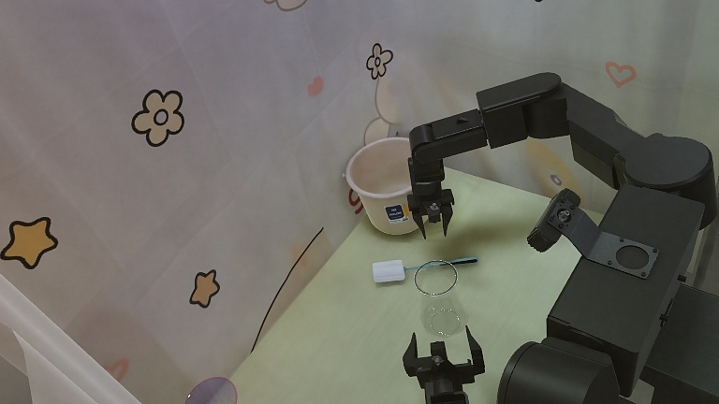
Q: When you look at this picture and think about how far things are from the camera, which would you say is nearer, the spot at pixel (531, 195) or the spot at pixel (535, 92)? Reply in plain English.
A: The spot at pixel (535, 92) is the nearer one.
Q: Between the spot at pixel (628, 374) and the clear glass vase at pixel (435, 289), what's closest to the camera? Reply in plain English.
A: Looks like the spot at pixel (628, 374).
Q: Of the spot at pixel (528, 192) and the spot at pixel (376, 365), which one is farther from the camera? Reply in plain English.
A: My answer is the spot at pixel (528, 192).
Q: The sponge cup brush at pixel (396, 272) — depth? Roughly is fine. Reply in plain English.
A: It's about 1.4 m away.
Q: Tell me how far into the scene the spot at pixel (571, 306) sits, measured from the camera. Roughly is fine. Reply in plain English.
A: Somewhere near 0.8 m.
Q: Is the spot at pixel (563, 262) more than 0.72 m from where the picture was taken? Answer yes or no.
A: Yes.
